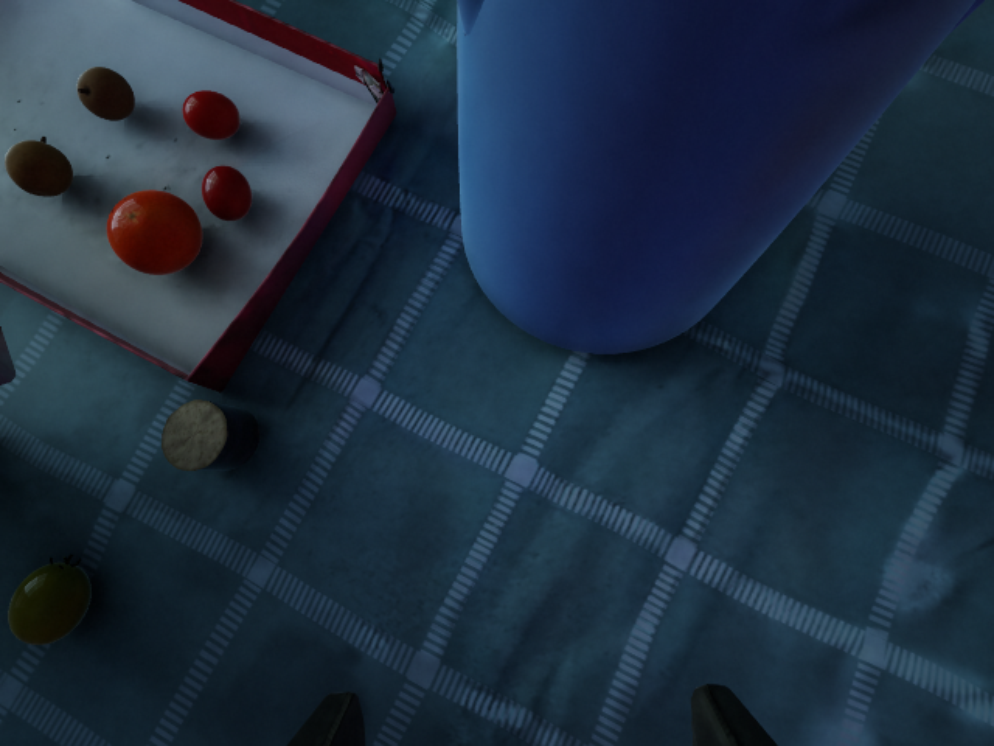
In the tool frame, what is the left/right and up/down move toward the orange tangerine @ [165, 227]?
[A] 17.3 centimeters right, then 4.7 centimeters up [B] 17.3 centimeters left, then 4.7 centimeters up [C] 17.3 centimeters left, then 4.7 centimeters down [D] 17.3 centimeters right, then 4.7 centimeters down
B
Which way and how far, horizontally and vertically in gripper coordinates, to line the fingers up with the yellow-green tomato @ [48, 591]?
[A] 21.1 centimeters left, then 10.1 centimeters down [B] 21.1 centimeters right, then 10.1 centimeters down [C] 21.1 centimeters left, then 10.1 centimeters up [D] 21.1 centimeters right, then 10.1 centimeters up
A
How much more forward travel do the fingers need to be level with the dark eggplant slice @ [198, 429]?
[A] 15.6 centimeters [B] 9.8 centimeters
A
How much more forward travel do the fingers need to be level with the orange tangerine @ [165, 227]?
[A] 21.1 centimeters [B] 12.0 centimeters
A
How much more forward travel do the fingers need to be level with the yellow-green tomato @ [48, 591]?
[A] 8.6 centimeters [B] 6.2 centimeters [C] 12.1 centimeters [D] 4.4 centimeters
C
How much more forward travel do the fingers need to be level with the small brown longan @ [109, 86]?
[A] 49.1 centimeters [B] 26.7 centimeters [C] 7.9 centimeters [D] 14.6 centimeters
B
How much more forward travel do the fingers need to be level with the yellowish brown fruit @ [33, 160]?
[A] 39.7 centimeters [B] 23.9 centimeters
B
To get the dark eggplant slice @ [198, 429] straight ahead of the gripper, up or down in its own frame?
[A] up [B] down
B
